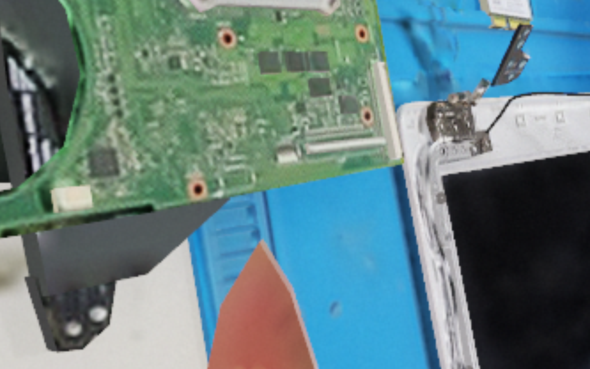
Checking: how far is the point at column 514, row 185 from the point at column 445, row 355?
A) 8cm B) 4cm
A
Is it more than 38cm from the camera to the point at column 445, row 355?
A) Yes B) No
B
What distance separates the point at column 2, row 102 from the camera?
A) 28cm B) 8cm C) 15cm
C
